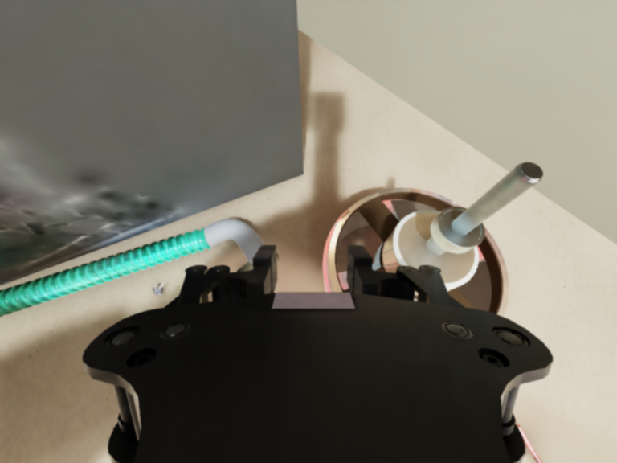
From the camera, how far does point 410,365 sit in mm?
45

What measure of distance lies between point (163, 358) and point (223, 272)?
45 mm

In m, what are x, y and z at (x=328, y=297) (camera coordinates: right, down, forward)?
(0.005, 0.017, 0.066)

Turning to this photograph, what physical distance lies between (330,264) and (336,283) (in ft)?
0.05

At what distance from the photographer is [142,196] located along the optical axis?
247mm

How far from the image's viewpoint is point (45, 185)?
0.20m

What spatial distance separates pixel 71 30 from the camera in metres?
0.13

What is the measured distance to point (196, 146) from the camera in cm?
22.6

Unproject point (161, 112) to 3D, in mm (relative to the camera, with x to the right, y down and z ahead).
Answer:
(-109, -88, 189)

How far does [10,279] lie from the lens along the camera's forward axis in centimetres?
26.6

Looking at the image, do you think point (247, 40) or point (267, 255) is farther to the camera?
point (247, 40)

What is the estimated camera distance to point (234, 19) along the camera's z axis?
0.523 ft

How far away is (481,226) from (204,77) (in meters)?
0.20

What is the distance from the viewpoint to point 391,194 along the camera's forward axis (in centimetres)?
22.4

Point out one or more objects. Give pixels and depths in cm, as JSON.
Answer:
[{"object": "spoked wheel", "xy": [413, 239], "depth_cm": 17.1}, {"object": "green ribbed hose", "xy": [71, 280], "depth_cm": 24.6}]

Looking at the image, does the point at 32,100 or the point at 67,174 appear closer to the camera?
the point at 32,100

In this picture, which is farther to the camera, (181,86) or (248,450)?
(181,86)

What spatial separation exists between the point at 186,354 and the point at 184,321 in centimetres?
1.2
